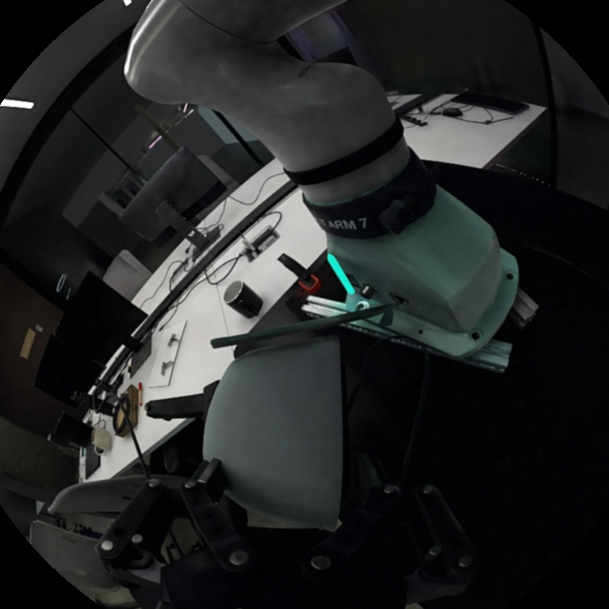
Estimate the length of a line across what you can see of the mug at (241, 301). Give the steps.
Physical size ≈ 8.2 cm
Endpoints: (235, 310), (252, 289)
Size in pixels = √((252 - 235)² + (310 - 289)²) = 27 px
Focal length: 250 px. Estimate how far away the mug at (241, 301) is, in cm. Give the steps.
Distance from the camera = focal length · physical size / size in pixels = 250 · 8.2 / 27 = 75.9 cm
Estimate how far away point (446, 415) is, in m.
0.21
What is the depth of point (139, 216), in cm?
116.3
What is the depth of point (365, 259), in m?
0.22
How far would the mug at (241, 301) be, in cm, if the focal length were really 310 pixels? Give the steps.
Distance from the camera = focal length · physical size / size in pixels = 310 · 8.2 / 27 = 94.1 cm
